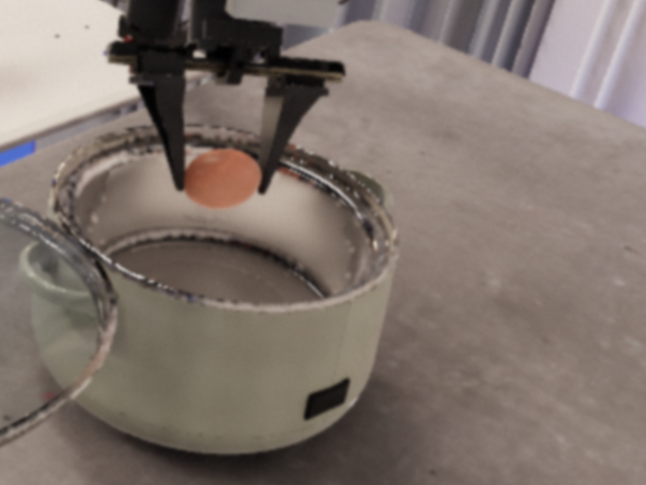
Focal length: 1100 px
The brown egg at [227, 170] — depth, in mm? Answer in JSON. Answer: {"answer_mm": 744}
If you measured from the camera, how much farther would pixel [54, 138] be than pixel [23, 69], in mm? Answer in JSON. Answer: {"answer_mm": 1495}
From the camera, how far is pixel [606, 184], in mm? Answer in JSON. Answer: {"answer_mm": 1249}
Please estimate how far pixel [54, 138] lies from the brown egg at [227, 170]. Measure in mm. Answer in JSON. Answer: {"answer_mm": 2011}
